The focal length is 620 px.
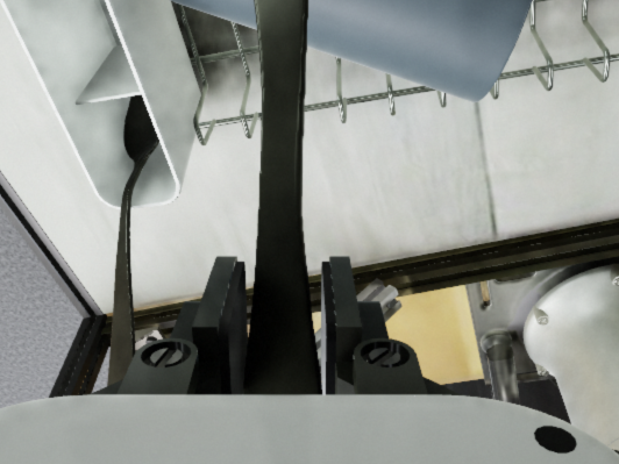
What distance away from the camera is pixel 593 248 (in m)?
0.422

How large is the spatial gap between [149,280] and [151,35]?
0.763ft

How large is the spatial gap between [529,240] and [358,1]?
24.8cm

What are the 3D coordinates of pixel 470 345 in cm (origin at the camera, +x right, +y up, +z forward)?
(13.2, -9.4, 50.9)

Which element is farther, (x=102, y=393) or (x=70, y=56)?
(x=70, y=56)

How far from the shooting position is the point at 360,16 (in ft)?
0.809

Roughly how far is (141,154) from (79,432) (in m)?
0.258

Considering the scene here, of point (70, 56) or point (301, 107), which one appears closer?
point (301, 107)

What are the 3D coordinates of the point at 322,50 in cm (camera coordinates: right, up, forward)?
(0.6, 8.0, 27.5)

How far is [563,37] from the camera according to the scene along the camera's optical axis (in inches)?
13.51

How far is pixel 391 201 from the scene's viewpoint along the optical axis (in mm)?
418

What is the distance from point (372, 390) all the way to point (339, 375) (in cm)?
1.5

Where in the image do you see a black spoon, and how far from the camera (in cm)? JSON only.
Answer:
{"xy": [139, 140], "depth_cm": 33.4}

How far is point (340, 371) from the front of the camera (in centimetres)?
12.2

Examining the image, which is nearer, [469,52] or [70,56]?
[469,52]

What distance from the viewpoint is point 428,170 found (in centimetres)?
40.1

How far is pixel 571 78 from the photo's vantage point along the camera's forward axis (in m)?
0.358

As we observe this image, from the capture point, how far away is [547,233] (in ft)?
1.403

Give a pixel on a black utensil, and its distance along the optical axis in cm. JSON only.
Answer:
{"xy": [284, 38], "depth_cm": 15.5}
